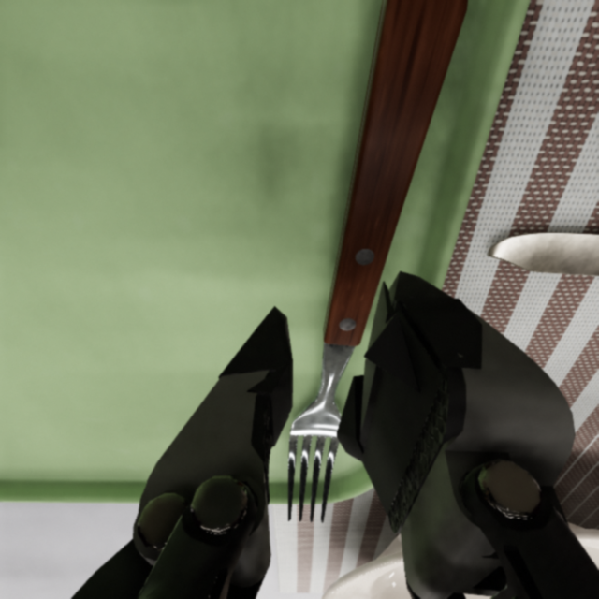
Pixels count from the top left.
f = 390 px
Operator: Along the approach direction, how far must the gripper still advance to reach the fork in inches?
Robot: around 0.7 inches
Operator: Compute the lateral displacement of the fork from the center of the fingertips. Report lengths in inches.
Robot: right by 0.7 inches
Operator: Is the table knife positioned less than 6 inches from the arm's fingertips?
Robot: yes
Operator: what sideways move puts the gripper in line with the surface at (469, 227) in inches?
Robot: right by 1.8 inches
